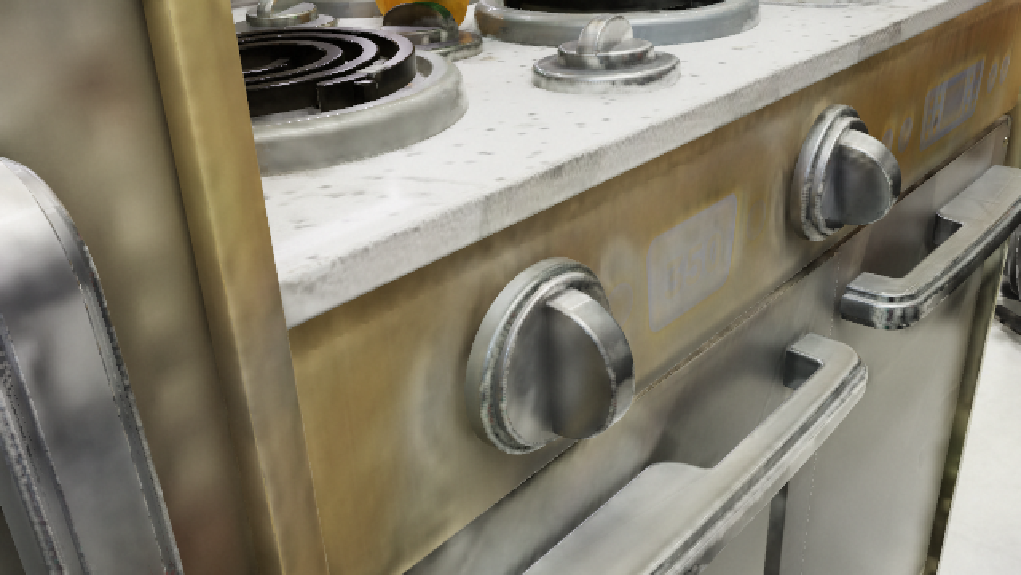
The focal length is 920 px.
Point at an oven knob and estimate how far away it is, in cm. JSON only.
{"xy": [544, 395], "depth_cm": 24.9}
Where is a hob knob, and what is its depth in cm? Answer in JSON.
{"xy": [594, 43], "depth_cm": 30.9}
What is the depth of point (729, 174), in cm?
32.9
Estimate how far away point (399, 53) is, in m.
0.29
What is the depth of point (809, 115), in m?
0.37
